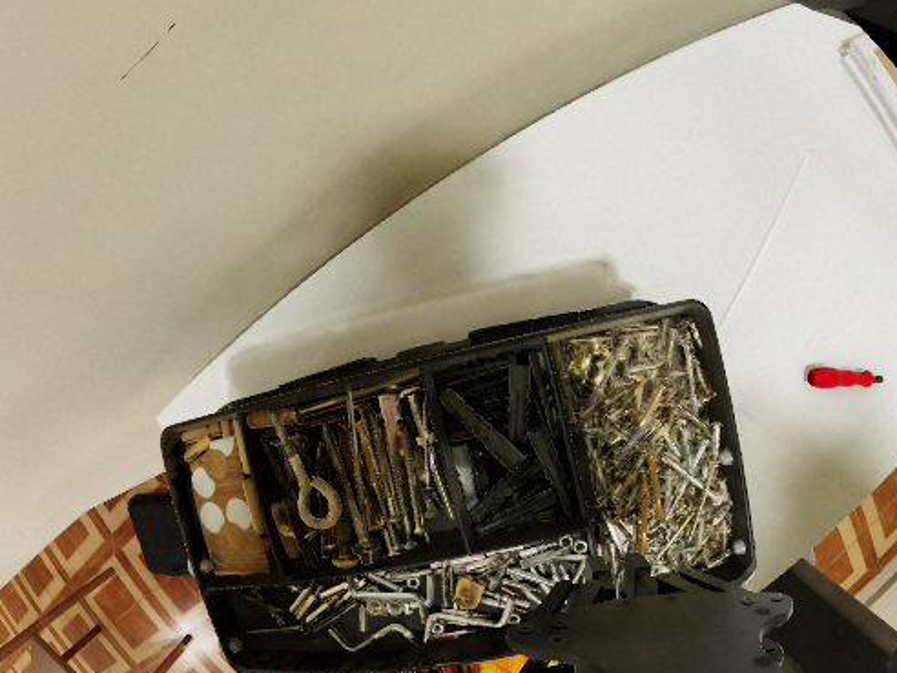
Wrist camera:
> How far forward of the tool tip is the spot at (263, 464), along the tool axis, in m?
0.034
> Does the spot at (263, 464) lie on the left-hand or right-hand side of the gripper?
left
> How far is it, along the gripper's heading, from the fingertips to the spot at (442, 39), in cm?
2.0
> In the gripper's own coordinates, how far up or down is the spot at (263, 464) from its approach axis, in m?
0.039 up
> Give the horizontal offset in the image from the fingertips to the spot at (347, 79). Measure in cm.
12.5 left
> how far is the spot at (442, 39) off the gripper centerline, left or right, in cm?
8.0 left
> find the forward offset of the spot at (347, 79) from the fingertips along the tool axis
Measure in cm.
0.7
